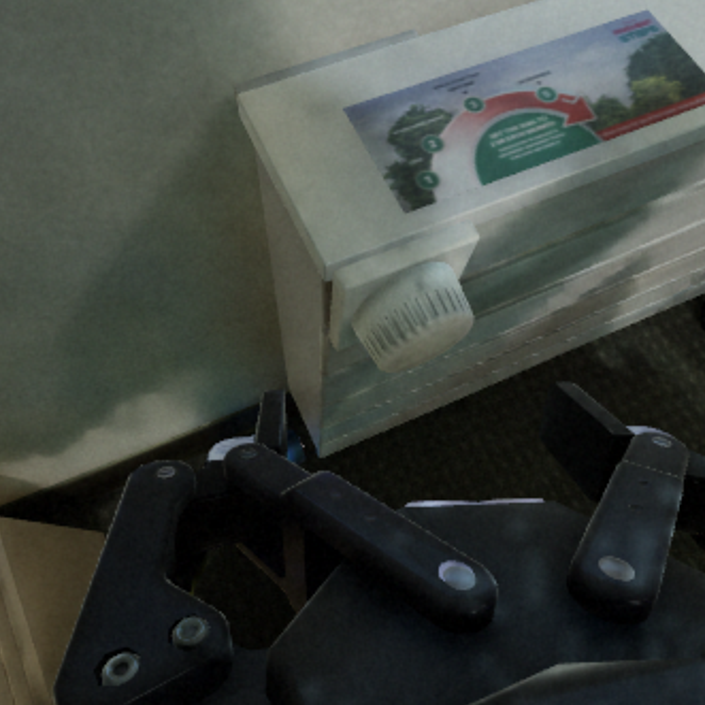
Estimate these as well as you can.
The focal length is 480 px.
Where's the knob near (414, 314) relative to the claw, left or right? Going by the photo, right.
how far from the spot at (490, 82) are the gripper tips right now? It measures 21.8cm.
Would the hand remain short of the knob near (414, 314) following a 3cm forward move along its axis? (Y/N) Y
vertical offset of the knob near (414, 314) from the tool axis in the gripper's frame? I'd say 0.6cm up.
